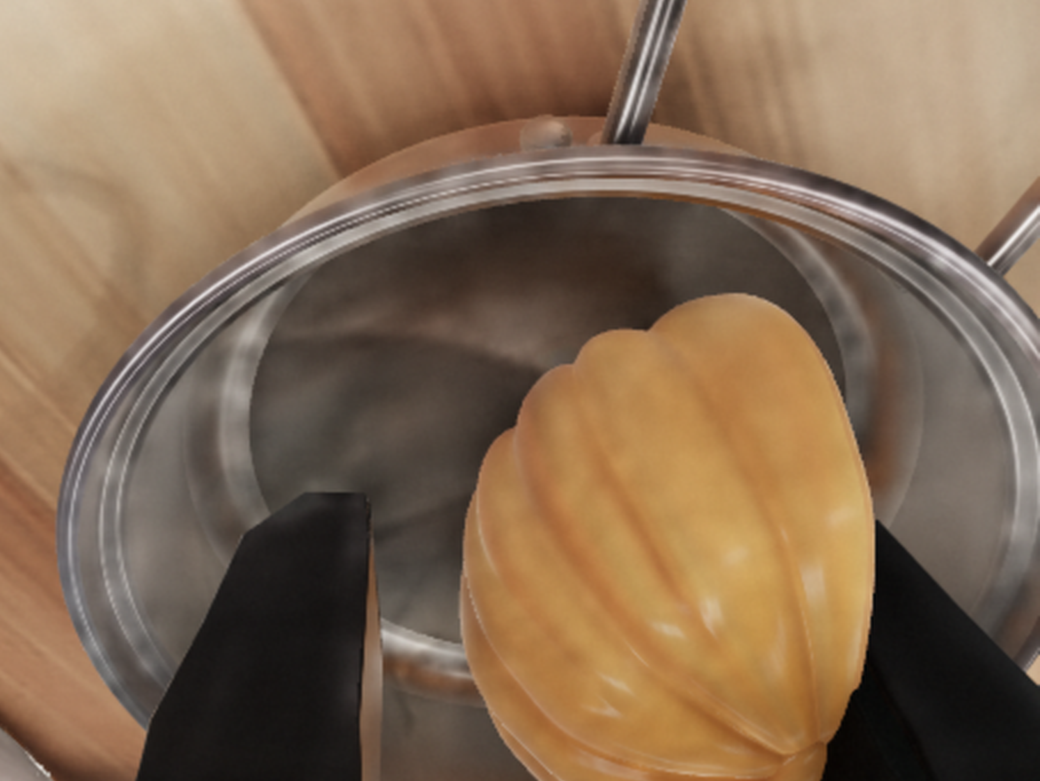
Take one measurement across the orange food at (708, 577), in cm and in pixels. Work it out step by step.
Actual size: about 3.7 cm
Opposite edges: (461, 577), (874, 577)
Size in the image = 874 - 461 = 413 px
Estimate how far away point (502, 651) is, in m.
0.08
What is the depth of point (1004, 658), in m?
0.07
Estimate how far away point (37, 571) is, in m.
0.12
